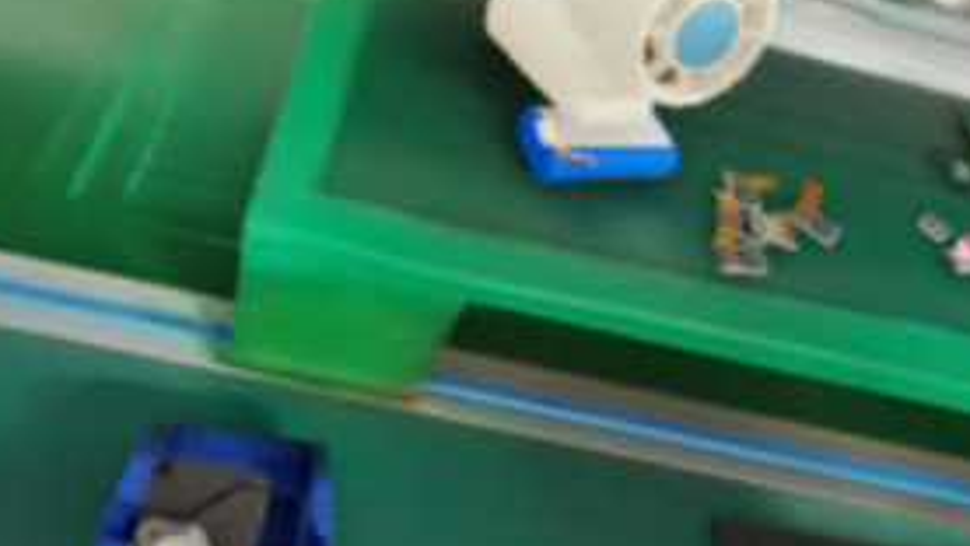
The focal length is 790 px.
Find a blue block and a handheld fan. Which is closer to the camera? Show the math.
Blue block: at (618, 155), depth: about 36.0 cm
Handheld fan: at (684, 26), depth: about 29.1 cm
Depths: 29.1 < 36.0
Closer: handheld fan
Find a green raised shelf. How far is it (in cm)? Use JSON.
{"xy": [383, 257], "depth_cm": 31.8}
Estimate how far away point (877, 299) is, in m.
0.36
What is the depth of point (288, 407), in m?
0.38
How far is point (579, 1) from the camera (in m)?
0.32
